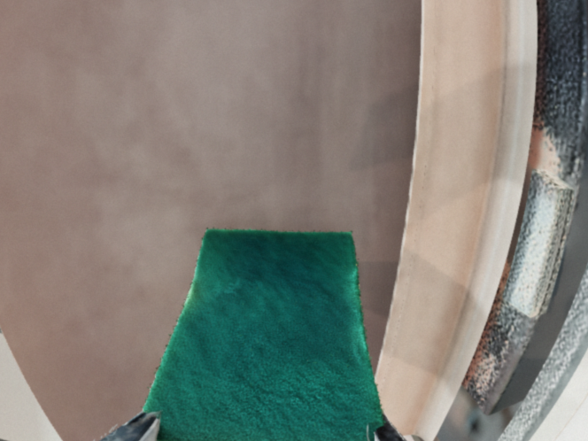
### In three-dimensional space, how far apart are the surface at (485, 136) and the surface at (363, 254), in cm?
10.8 centimetres

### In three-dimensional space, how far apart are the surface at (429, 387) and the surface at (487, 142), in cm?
18.8 centimetres

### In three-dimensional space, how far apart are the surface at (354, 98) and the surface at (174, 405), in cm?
17.3 centimetres

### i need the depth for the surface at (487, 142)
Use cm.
16.8 centimetres

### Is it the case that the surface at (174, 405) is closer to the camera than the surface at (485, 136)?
yes

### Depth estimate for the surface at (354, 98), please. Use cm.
18.5 centimetres

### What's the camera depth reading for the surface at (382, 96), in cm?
18.7 centimetres

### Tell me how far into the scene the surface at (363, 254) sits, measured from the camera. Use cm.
22.2 centimetres

